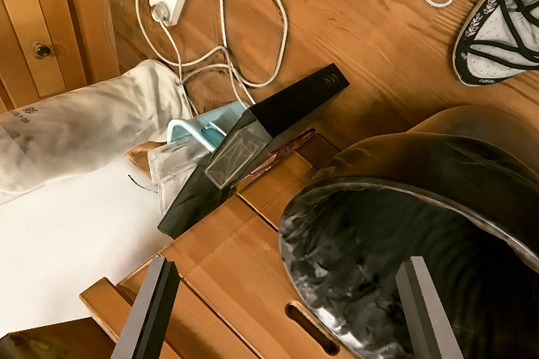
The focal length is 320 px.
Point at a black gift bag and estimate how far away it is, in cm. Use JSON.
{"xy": [289, 123], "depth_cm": 42.6}
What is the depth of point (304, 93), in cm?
46.5
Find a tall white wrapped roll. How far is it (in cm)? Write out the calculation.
Position in the image: (126, 102)
Edges: (55, 96), (84, 174)
Span in pixels = √((84 − 55)² + (174 − 96)²) = 83 px
Real span ≈ 16.9 cm
Depth = focal length × real span ÷ span in pixels = 320 × 16.9 ÷ 83 = 65.2 cm
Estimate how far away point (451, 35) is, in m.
0.412
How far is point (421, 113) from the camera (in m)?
0.489
